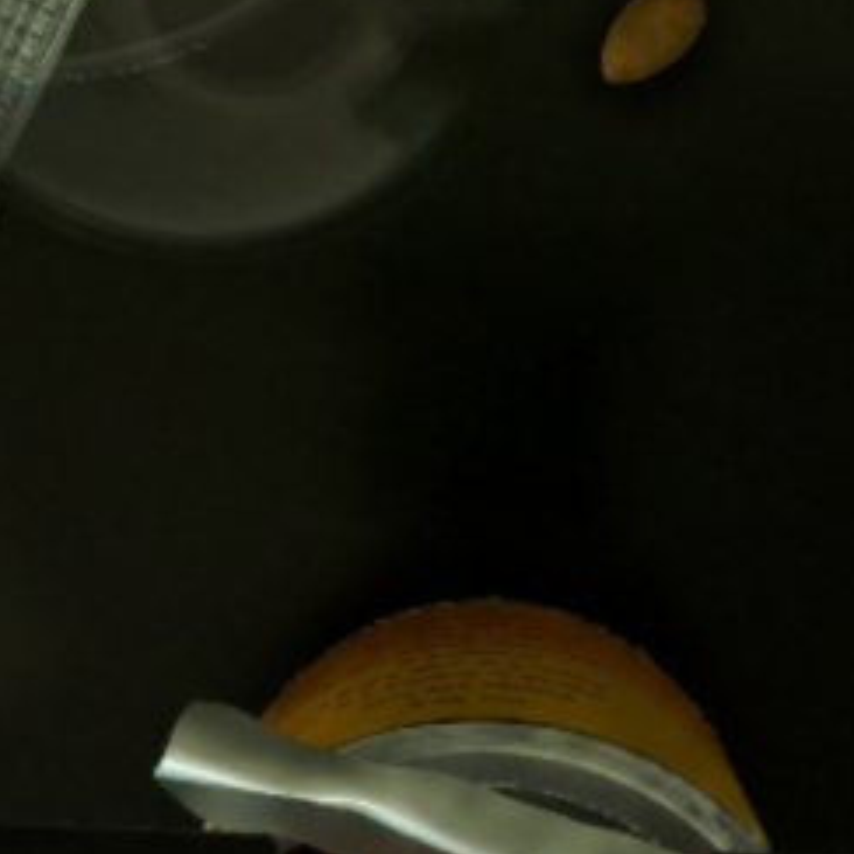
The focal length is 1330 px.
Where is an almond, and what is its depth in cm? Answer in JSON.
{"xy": [649, 22], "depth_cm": 20.3}
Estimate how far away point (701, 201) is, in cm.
21.2
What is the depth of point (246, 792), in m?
0.141
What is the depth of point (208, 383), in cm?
21.3
